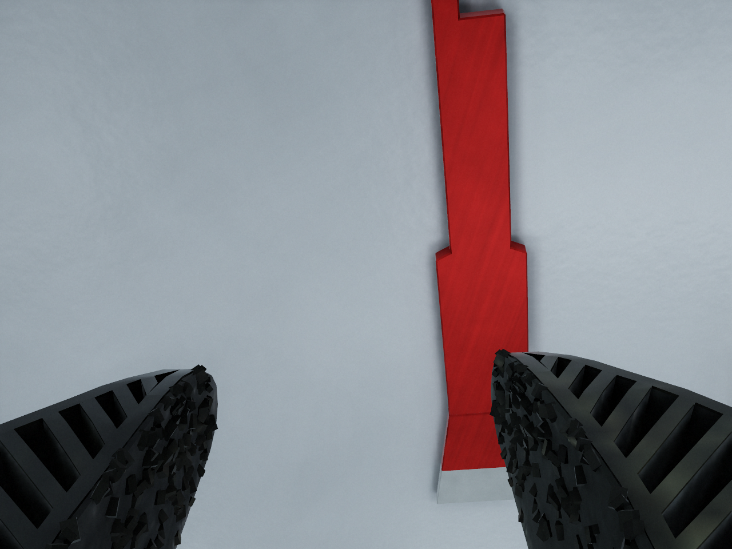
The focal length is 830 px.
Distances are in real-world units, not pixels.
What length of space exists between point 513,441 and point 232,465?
0.142 meters

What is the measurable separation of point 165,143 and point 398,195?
0.045 metres

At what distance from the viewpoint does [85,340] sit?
0.601 ft

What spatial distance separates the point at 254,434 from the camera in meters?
0.199

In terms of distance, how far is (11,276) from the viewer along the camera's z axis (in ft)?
0.570

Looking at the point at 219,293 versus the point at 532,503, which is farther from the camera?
the point at 219,293

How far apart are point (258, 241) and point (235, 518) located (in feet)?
0.283

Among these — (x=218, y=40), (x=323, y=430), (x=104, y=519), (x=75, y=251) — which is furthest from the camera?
(x=323, y=430)

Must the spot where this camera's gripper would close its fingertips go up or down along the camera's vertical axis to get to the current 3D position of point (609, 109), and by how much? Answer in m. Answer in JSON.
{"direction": "up", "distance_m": 0.038}

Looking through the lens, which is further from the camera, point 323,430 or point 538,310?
point 323,430

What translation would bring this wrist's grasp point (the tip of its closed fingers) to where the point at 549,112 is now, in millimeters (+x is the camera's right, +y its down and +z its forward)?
(34, -37, 68)

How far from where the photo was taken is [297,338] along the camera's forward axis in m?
0.181

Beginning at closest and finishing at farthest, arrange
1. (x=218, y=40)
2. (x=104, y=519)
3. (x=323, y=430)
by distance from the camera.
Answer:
(x=104, y=519)
(x=218, y=40)
(x=323, y=430)

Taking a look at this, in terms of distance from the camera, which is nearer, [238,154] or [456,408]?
[238,154]

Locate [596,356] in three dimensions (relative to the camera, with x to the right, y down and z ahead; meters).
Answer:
(0.051, 0.018, 0.182)

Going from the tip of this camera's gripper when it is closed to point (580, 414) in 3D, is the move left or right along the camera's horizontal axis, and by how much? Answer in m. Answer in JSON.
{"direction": "right", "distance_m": 0.017}

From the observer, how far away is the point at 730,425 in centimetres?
6.0

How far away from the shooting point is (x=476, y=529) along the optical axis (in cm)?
21.6

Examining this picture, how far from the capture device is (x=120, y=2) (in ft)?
0.462

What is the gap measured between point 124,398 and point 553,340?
0.418ft

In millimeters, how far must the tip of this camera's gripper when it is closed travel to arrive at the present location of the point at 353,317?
96

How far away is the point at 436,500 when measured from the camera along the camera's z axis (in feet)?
0.678

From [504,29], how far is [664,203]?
49 millimetres

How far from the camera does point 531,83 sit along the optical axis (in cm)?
14.7

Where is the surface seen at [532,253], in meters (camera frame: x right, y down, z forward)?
(0.033, -0.004, 0.167)

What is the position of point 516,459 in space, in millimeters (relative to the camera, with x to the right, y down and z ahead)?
(13, 17, 75)

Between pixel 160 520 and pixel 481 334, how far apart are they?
0.114m
